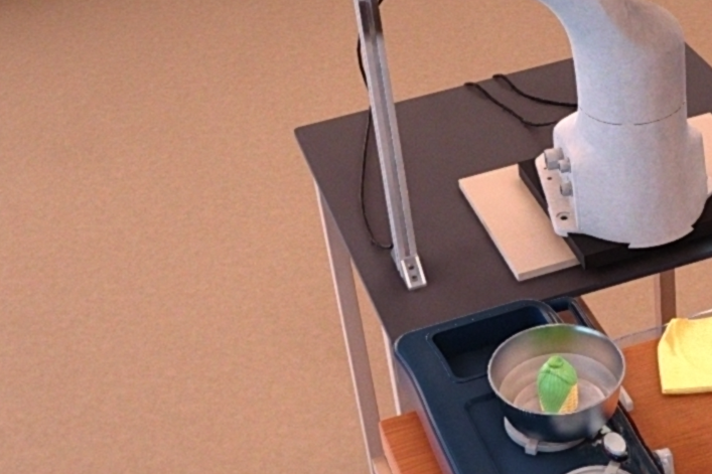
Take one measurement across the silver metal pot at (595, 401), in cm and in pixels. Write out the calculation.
Real span ≈ 11.4 cm
Edges: (490, 383), (621, 383)
Apparent span = 621 - 490 = 131 px
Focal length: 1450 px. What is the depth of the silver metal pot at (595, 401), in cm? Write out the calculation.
Distance = focal length * real span / apparent span = 1450 * 11.4 / 131 = 126.2 cm
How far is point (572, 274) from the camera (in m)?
1.524
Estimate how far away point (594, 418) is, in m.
1.214
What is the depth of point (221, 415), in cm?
248.3
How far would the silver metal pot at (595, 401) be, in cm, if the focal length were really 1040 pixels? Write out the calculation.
Distance = focal length * real span / apparent span = 1040 * 11.4 / 131 = 90.5 cm
